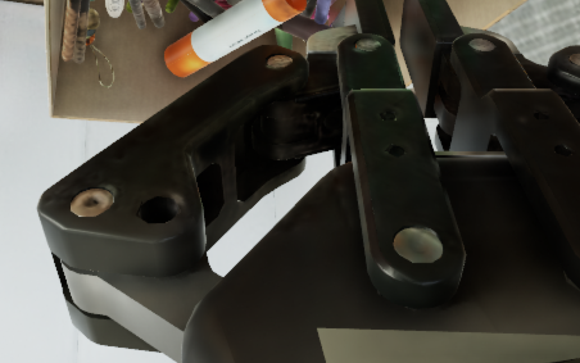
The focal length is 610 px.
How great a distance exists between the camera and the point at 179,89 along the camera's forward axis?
16.23 inches

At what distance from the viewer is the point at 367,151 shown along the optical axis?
0.09 m

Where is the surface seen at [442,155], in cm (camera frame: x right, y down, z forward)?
(2.5, -0.4, 9.9)

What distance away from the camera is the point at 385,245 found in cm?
7.6

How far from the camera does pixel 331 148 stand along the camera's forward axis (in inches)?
5.08

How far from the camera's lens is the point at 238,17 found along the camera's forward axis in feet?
1.16

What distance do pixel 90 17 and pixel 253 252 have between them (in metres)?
0.33

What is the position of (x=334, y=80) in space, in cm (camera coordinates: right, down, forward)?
(0.9, -2.1, 12.2)

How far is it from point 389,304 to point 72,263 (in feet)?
0.15

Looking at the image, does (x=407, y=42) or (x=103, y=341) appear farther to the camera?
(x=407, y=42)

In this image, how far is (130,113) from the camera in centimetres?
39.9

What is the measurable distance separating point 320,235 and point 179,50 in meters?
0.33

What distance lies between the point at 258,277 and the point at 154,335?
0.062ft

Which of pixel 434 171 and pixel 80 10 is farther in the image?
pixel 80 10

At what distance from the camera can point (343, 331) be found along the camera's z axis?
7.5 cm

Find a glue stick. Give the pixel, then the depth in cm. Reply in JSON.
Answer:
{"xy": [241, 23], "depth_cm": 35.5}

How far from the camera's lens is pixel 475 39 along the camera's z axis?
0.12 meters
